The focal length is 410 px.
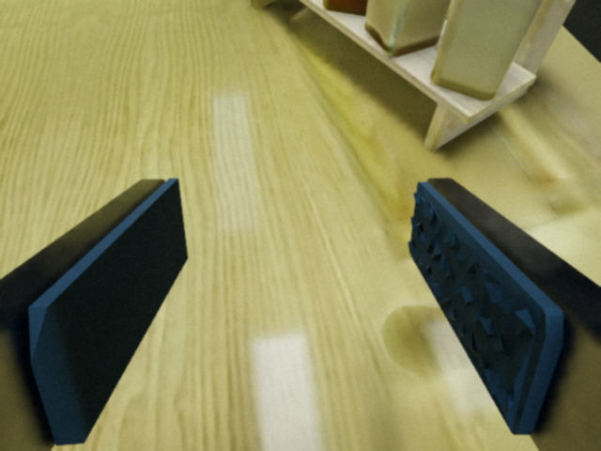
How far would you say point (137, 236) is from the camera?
69 millimetres

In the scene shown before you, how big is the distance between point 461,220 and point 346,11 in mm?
298

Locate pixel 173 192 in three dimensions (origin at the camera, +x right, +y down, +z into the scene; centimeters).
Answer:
(-2.7, -0.7, 8.9)

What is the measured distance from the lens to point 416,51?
292 mm

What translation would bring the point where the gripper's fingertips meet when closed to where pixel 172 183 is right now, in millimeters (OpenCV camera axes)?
(-27, -7, -8)

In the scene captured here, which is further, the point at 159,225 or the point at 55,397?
the point at 159,225

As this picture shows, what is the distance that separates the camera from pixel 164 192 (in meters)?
0.083

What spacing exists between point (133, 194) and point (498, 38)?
229mm

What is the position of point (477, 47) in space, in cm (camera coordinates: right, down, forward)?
(10.3, -10.3, 24.0)

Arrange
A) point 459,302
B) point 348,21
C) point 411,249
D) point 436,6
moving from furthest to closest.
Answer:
1. point 348,21
2. point 436,6
3. point 411,249
4. point 459,302

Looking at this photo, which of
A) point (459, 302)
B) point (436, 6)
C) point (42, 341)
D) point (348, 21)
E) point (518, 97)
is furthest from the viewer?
point (518, 97)

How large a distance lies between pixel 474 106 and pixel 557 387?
25.1 centimetres

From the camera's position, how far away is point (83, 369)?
2.03 inches

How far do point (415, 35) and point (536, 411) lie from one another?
11.00 inches

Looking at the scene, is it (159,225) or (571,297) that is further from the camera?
(159,225)

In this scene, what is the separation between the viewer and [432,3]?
0.264 metres

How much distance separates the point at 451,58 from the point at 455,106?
2.9cm

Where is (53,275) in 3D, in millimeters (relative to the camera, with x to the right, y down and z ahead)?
(-31, 6, 51)

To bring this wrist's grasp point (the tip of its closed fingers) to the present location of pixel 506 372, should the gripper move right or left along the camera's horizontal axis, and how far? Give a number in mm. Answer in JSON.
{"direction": "right", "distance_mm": 27}

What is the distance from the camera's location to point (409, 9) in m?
0.260

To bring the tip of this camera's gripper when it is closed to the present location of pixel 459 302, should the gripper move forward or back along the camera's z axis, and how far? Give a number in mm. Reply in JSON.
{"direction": "back", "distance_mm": 28}

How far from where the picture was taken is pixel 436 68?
0.264 meters

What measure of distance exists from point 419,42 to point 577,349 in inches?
11.25

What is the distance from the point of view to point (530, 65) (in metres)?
0.305

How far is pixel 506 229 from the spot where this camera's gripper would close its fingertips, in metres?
0.046

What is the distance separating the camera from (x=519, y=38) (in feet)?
0.743

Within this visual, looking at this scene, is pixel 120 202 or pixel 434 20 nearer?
pixel 120 202
